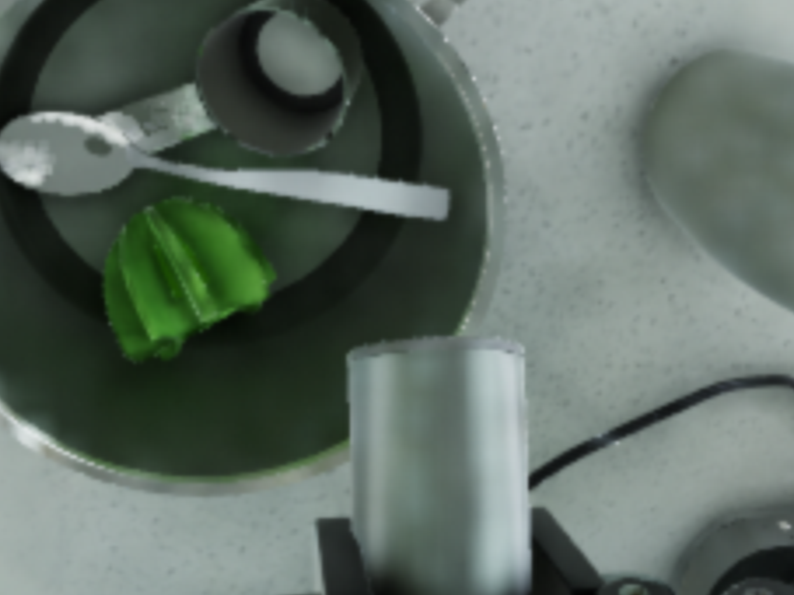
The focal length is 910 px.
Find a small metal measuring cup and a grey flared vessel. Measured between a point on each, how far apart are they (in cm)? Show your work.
Small metal measuring cup: pixel (285, 64), depth ≈ 30.9 cm
Grey flared vessel: pixel (711, 155), depth ≈ 28.7 cm
Offset in the image plane ≈ 15.2 cm
Depth offset = 30.9 - 28.7 = 2.2 cm
Distance = sqrt(offset in the image plane^2 + depth offset^2) = sqrt(15.2^2 + 2.2^2) = 15.4 cm
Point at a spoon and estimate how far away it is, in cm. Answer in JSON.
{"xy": [43, 148], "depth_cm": 31.8}
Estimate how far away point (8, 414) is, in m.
0.265
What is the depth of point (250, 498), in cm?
41.4
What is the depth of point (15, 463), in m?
0.398
